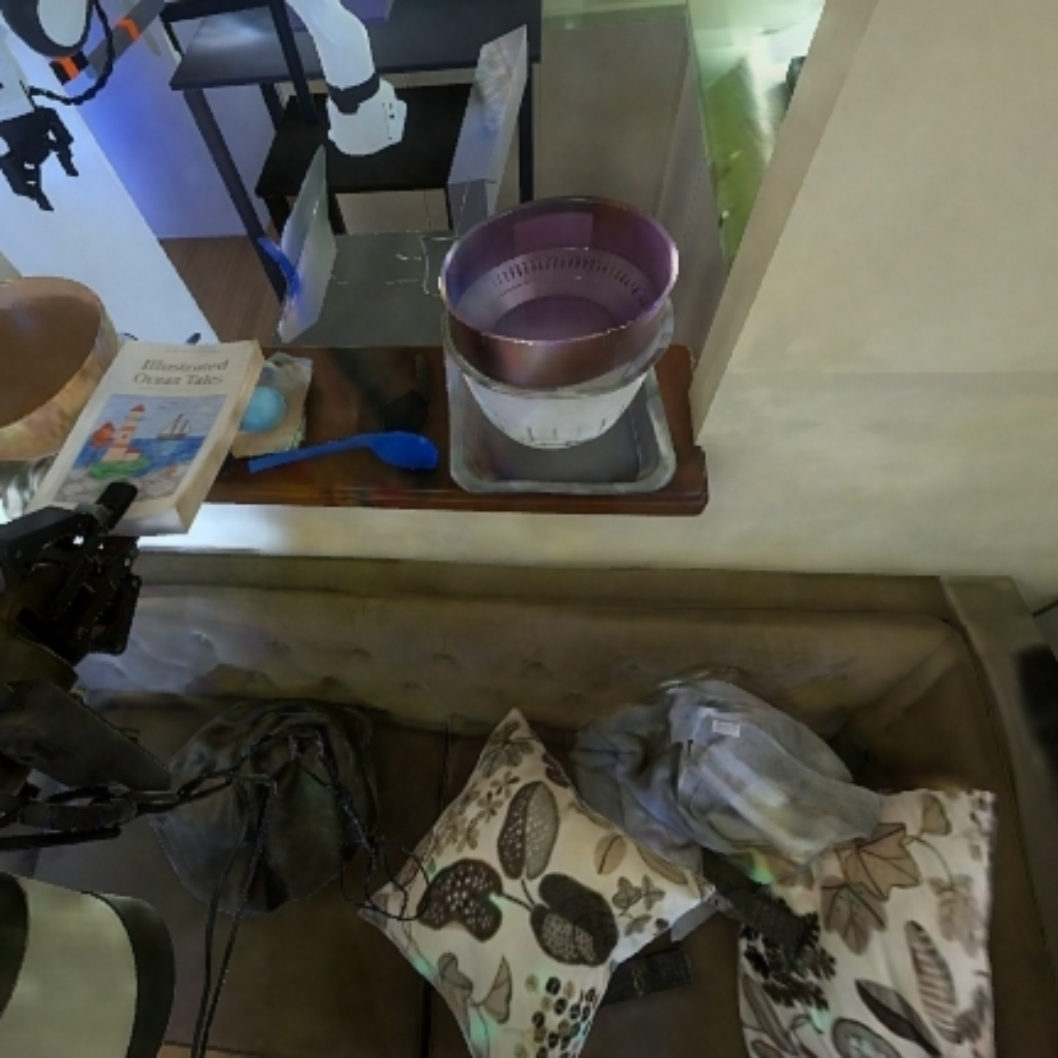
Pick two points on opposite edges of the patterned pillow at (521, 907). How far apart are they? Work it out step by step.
True span ≈ 35.8 cm
Endpoints: (445, 1000), (599, 815)
Apparent span = √((599 − 445)² + (1000 − 815)²) = 241 px
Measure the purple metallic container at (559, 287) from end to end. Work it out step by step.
True span ≈ 23.6 cm
Endpoints: (448, 316), (677, 265)
Apparent span = √((677 − 448)² + (316 − 265)²) = 235 px
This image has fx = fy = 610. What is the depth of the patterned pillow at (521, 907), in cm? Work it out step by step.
Distance = focal length × true span / apparent span = 610 × 35.8 / 241 = 90.6 cm
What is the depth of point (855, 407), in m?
0.681
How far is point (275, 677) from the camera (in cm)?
121.3
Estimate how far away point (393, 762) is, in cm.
124.3
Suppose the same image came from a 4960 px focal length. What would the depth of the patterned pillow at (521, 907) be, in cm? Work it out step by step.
Distance = focal length × true span / apparent span = 4960 × 35.8 / 241 = 736.8 cm
